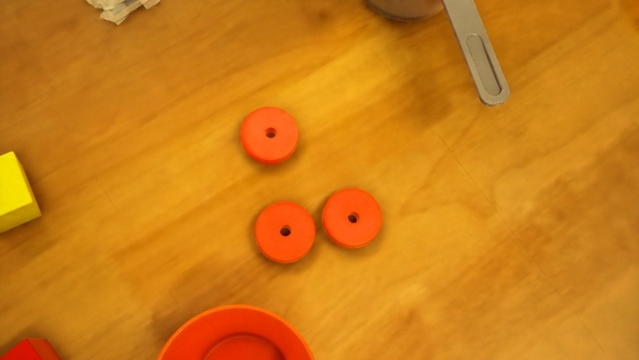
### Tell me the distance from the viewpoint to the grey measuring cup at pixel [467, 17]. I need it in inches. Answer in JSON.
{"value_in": 14.1}

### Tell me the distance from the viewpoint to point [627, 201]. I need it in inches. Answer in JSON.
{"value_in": 15.6}

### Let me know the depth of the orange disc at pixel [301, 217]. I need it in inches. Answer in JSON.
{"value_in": 14.3}

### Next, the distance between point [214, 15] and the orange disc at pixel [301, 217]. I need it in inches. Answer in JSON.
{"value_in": 6.2}

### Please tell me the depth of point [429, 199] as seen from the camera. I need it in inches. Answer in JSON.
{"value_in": 15.2}

